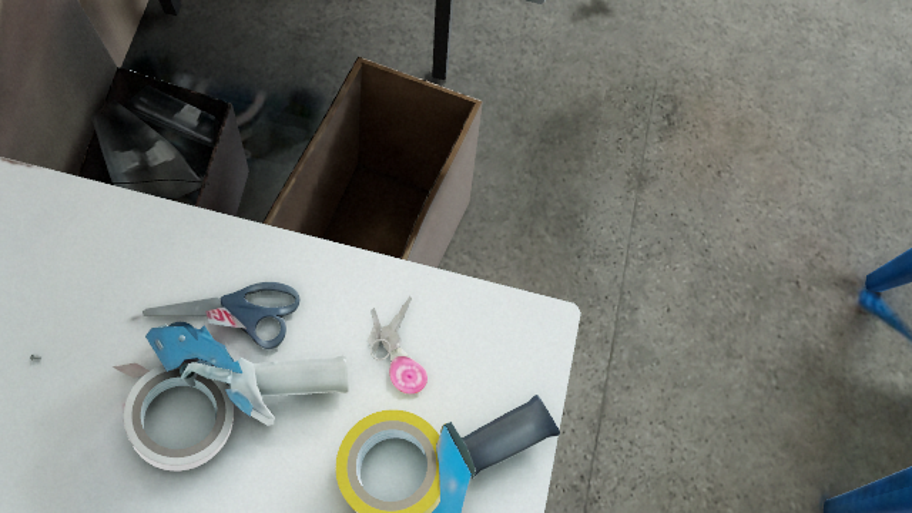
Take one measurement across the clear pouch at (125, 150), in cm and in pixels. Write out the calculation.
True span ≈ 20.3 cm
Edges: (94, 125), (183, 196)
Span in the image = √((183 − 94)² + (196 − 125)²) = 114 px
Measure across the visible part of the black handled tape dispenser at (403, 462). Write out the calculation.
True span ≈ 20.5 cm
Edges: (334, 469), (522, 451)
Span in the image = √((522 − 334)² + (469 − 451)²) = 189 px
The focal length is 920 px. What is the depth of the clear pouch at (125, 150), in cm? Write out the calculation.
Depth = focal length × true span / span in the image = 920 × 20.3 / 114 = 163.8 cm
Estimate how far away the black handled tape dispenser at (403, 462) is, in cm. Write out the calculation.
Depth = focal length × true span / span in the image = 920 × 20.5 / 189 = 99.8 cm
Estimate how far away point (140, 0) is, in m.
2.01
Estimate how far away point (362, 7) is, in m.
2.08
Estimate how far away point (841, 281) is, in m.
1.94
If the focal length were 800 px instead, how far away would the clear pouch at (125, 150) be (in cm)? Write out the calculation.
Depth = focal length × true span / span in the image = 800 × 20.3 / 114 = 142.5 cm
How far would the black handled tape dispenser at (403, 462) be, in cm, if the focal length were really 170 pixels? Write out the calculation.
Depth = focal length × true span / span in the image = 170 × 20.5 / 189 = 18.4 cm
